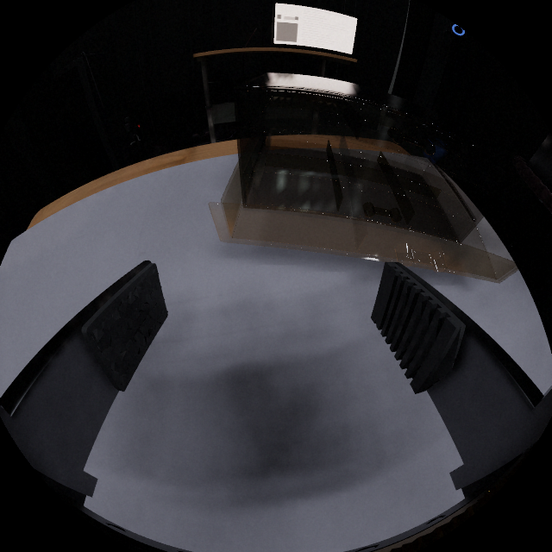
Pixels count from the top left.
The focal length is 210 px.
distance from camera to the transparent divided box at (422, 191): 132 mm
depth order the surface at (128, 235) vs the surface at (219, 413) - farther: the surface at (128, 235)
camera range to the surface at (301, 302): 135 mm
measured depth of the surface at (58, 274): 136 mm
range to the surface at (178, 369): 109 mm
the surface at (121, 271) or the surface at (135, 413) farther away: the surface at (121, 271)
